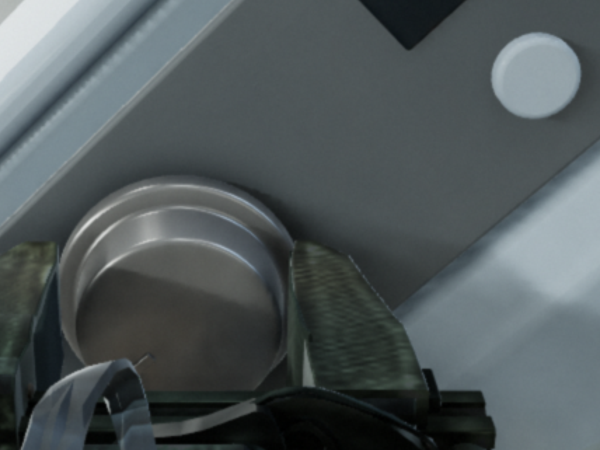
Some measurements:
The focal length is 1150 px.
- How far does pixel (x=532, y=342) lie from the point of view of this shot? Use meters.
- About 0.226 m from the camera.
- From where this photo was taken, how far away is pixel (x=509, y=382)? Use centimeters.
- The depth is 22.9 cm.
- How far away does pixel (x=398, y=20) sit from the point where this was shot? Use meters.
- About 0.212 m.
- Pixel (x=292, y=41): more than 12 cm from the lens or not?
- yes
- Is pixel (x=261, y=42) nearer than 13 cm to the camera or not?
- no
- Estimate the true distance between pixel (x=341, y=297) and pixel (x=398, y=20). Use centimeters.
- The distance is about 5.3 cm.
